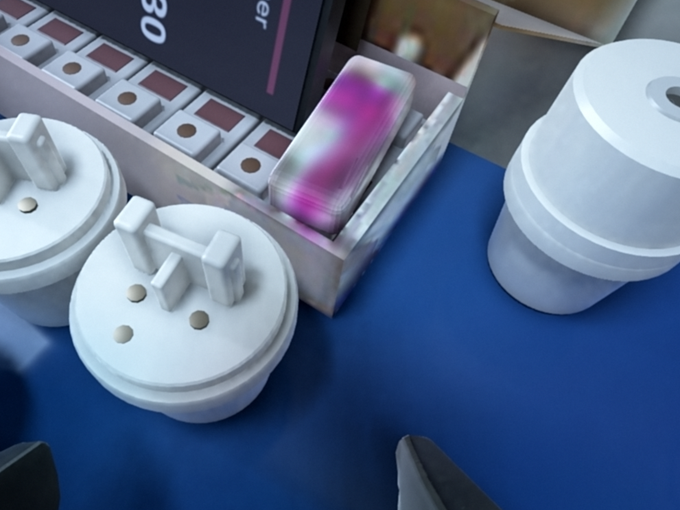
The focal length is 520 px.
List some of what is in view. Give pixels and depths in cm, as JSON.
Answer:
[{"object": "white cup", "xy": [647, 182], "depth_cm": 11.1}]

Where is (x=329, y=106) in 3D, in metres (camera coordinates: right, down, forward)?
(-0.003, -0.041, 0.146)

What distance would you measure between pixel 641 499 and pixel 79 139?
171 mm

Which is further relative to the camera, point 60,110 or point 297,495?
point 60,110

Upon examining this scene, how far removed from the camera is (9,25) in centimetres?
18.2

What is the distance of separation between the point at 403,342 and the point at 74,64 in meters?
0.14

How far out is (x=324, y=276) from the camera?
5.50 inches

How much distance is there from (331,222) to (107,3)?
0.365 ft

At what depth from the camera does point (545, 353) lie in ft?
0.52

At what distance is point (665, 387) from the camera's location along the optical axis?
155 millimetres

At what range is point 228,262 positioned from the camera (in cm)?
9.6

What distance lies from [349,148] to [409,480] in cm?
8.6

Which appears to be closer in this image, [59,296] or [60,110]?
[59,296]

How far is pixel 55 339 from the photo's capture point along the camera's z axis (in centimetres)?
14.3

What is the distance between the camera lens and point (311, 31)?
143 mm

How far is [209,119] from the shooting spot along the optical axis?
165 millimetres

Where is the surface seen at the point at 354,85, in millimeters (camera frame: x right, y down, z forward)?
(4, -48, 152)
